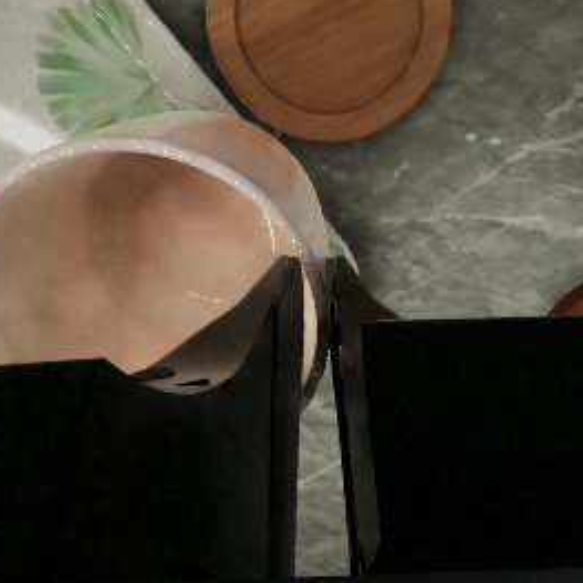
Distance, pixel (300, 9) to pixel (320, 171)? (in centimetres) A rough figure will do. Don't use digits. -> six centimetres
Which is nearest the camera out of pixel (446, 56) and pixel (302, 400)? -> pixel (302, 400)
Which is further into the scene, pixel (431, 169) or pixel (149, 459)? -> pixel (431, 169)
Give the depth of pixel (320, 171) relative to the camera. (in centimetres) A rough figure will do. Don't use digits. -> twenty-five centimetres
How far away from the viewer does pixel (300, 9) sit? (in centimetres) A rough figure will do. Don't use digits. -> twenty-one centimetres
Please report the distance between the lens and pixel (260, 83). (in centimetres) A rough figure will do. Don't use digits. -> twenty-three centimetres
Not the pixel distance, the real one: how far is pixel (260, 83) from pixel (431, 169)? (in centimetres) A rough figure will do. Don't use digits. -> eight centimetres
